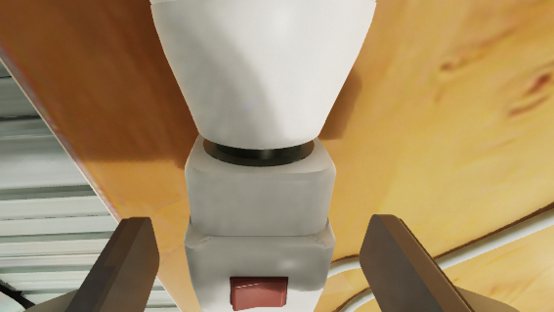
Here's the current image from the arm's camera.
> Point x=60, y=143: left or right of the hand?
left
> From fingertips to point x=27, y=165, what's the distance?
0.131 m
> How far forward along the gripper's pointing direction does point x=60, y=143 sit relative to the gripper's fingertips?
0.046 m
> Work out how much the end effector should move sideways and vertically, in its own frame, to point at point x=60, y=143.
0.093 m left, then 0.010 m up
